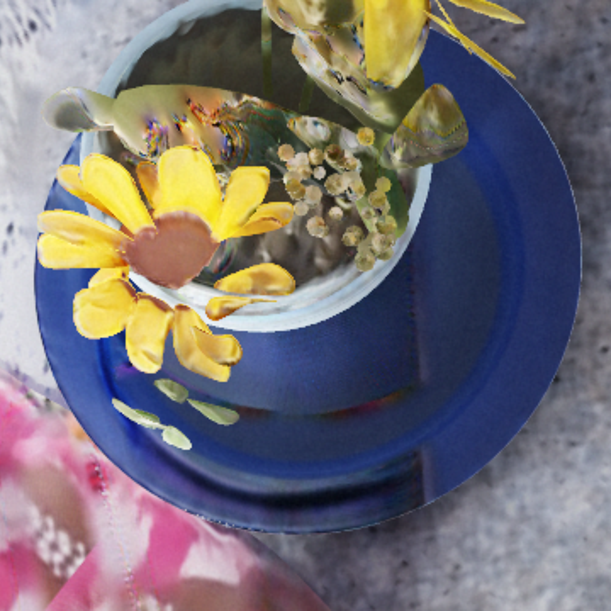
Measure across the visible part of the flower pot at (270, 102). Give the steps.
Physical span ≈ 12.8 cm
Edges: (160, 17), (364, 296)
Span in the image = √((364 − 160)² + (296 − 17)²) = 346 px
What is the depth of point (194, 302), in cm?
86.7
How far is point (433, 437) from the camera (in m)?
0.891
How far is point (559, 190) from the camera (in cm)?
89.8
